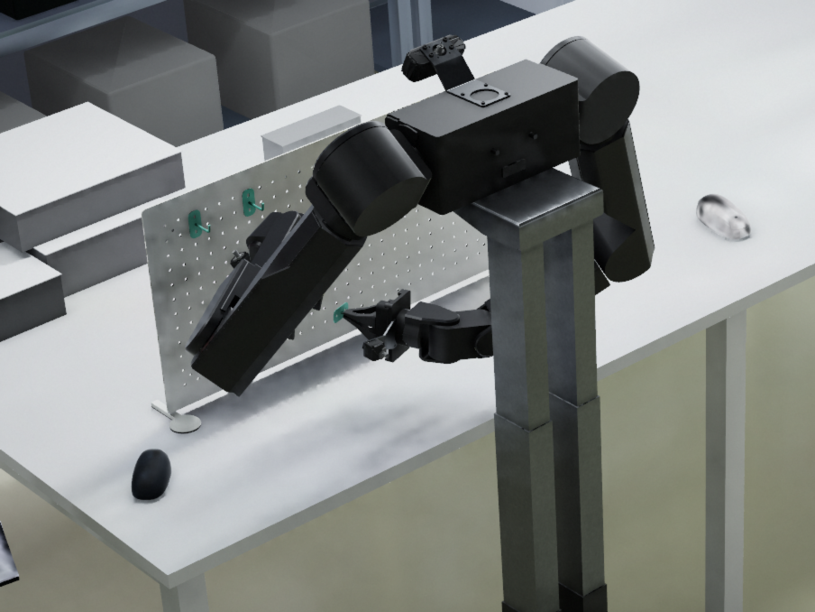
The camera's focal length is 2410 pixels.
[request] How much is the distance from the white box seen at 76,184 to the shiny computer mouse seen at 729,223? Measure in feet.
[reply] Going straight from the white box seen at 76,184 to the shiny computer mouse seen at 729,223 covers 3.8 feet.
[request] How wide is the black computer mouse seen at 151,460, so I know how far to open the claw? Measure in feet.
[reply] The width of the black computer mouse seen at 151,460 is 0.2 feet.
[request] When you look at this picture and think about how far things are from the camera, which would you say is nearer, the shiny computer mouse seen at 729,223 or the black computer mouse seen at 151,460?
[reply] Of the shiny computer mouse seen at 729,223 and the black computer mouse seen at 151,460, the one in front from the camera's view is the black computer mouse.
